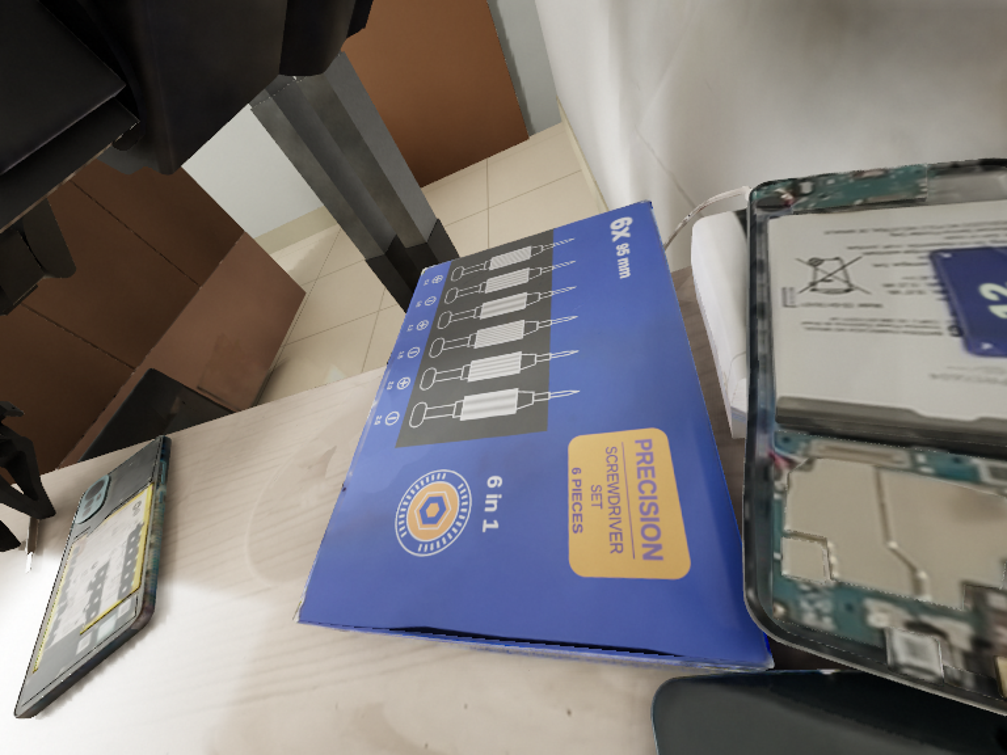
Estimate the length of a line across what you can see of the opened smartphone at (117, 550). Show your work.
Real size ≈ 16.3 cm
Edges: (76, 682), (153, 439)
Size in the image = √((153 − 76)² + (682 − 439)²) = 255 px
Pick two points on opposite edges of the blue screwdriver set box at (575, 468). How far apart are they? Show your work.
Real size ≈ 15.4 cm
Edges: (324, 535), (713, 432)
Size in the image = √((713 − 324)² + (535 − 432)²) = 402 px
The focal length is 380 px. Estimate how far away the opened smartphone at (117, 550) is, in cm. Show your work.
Distance = focal length × real size / size in the image = 380 × 16.3 / 255 = 24.3 cm
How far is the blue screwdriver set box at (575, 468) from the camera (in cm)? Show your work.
Distance = focal length × real size / size in the image = 380 × 15.4 / 402 = 14.6 cm
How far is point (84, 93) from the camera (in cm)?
9.5
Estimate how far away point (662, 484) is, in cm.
12.1
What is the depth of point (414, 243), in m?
0.687
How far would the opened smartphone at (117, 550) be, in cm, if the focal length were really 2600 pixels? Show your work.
Distance = focal length × real size / size in the image = 2600 × 16.3 / 255 = 166.2 cm
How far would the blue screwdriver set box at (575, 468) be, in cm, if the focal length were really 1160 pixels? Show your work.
Distance = focal length × real size / size in the image = 1160 × 15.4 / 402 = 44.4 cm
